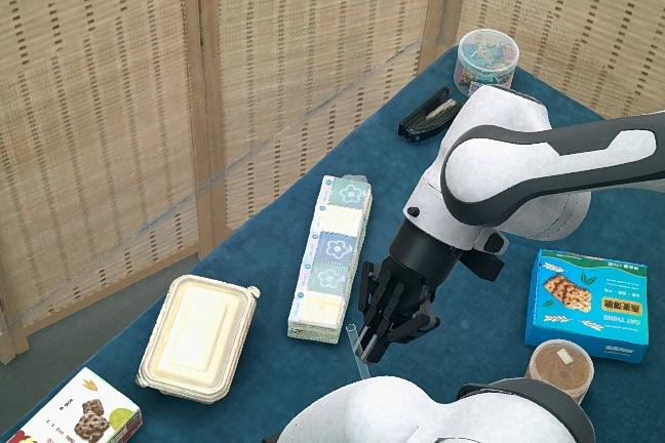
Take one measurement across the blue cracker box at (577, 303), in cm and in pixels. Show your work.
True size ≈ 16.3 cm
Opposite edges: (529, 295), (647, 315)
Size in pixels = √((647 - 529)² + (315 - 295)²) = 120 px
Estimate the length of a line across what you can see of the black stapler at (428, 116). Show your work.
True size ≈ 5.6 cm
Opposite edges: (419, 105), (442, 132)
Size in pixels = √((442 - 419)² + (132 - 105)²) = 35 px
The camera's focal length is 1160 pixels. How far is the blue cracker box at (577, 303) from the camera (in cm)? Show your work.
Depth = focal length × true size / size in pixels = 1160 × 16.3 / 120 = 157.6 cm
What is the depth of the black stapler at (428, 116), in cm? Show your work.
Depth = focal length × true size / size in pixels = 1160 × 5.6 / 35 = 185.6 cm
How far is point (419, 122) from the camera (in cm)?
183.7
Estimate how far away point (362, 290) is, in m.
1.343
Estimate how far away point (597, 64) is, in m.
2.166
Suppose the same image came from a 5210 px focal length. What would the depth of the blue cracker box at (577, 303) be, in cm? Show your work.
Depth = focal length × true size / size in pixels = 5210 × 16.3 / 120 = 707.7 cm
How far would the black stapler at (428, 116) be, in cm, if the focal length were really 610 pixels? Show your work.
Depth = focal length × true size / size in pixels = 610 × 5.6 / 35 = 97.6 cm
